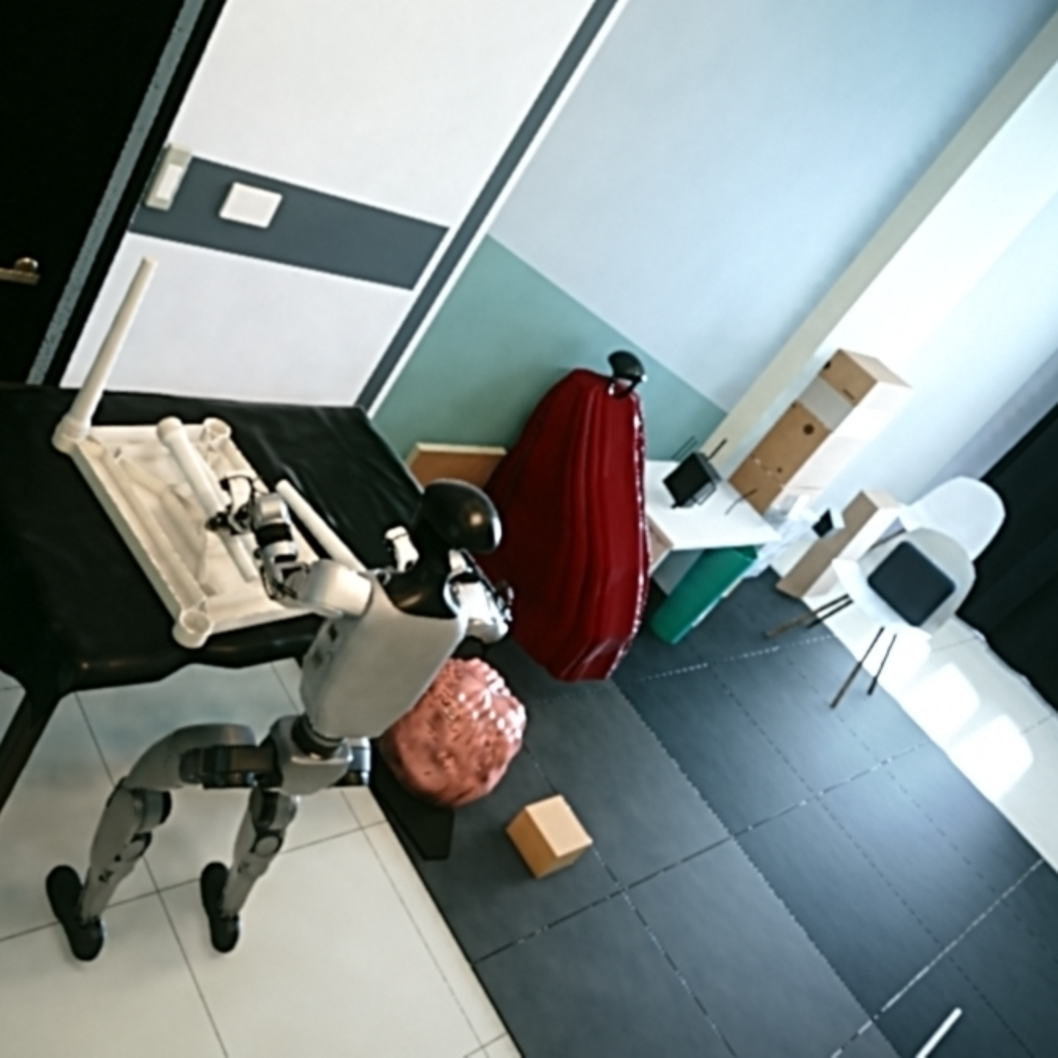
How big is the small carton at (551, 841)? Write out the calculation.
Real size ≈ 20.5 cm
Endpoints: (528, 806), (567, 864)
Size in the image = √((567 - 528)² + (864 - 806)²) = 70 px
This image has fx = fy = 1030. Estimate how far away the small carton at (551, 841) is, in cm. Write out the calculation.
Distance from the camera = focal length · real size / size in the image = 1030 · 20.5 / 70 = 301.6 cm
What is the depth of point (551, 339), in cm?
323.4
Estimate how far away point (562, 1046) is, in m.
2.493
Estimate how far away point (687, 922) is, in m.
3.053
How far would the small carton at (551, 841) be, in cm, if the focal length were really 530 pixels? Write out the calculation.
Distance from the camera = focal length · real size / size in the image = 530 · 20.5 / 70 = 155.2 cm
